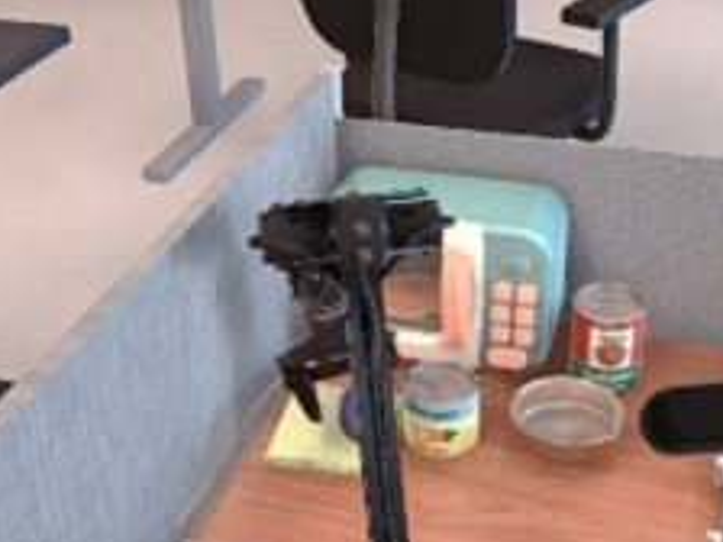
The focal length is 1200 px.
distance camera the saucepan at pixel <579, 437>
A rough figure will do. approx. 105 centimetres
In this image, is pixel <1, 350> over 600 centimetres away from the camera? no
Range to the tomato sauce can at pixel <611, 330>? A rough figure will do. approx. 106 centimetres
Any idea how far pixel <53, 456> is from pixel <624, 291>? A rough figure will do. approx. 57 centimetres
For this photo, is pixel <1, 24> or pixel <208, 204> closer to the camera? pixel <208, 204>
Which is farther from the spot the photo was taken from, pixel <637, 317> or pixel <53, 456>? pixel <637, 317>
